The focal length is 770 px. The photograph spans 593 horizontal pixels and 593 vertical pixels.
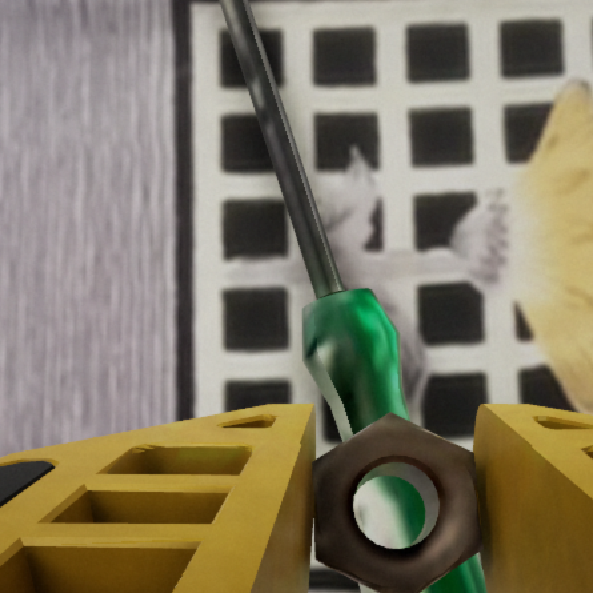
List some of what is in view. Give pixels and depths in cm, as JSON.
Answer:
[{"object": "large brown nut", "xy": [460, 540], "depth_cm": 8.1}, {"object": "green screwdriver", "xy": [364, 331], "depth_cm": 14.4}]

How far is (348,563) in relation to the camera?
81 millimetres

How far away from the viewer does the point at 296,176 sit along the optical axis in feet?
0.53

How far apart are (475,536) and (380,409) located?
0.06 m

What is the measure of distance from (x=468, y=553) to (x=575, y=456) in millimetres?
23

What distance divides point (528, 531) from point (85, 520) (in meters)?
0.04

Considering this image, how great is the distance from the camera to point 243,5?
0.559 ft

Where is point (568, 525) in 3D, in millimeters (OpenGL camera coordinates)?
(21, -18, -58)

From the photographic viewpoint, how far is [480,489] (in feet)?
0.29

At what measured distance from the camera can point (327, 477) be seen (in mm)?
84

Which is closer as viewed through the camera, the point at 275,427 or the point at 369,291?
the point at 275,427

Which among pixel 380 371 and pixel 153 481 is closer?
pixel 153 481

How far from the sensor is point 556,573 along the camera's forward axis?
61 mm

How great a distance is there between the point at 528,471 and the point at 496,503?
0.046 feet

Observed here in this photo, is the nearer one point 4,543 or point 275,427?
point 4,543

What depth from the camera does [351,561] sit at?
0.08m

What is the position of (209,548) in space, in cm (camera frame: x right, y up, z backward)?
(-0.5, -1.5, -4.5)

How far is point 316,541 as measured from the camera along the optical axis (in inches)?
3.25
